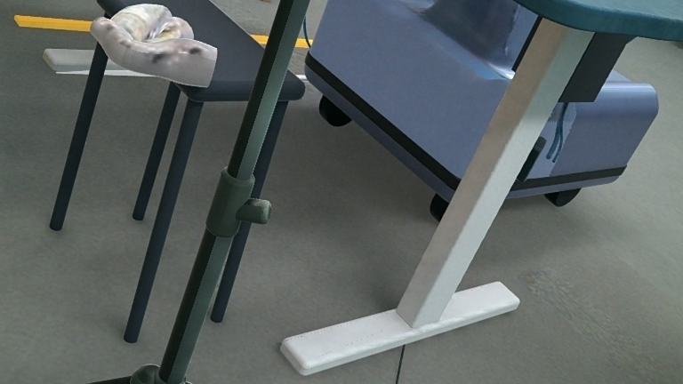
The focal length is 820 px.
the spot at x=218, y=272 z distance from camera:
0.6 metres
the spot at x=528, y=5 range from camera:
0.9 metres
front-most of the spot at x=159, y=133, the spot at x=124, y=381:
The spot at x=124, y=381
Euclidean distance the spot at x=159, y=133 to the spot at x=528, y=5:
0.8 metres
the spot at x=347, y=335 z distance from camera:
1.4 metres
